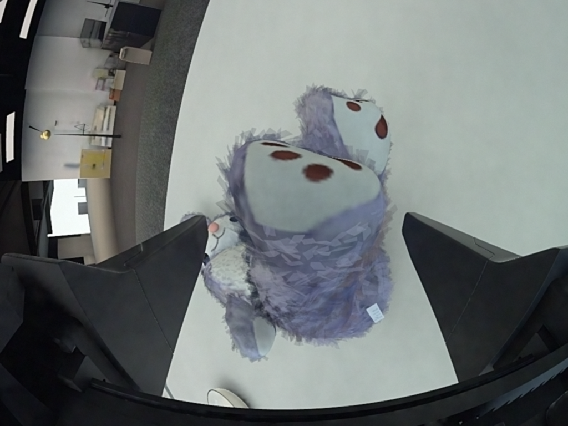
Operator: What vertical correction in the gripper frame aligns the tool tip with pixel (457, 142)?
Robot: 2.7 cm up
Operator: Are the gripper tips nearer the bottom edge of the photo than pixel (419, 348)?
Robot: no
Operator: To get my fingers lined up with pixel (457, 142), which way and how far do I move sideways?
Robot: 12.5 cm right
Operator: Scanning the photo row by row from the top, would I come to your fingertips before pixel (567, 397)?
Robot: yes
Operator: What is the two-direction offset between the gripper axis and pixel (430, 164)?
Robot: 10.9 cm right and 0.5 cm up
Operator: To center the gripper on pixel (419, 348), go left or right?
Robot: right
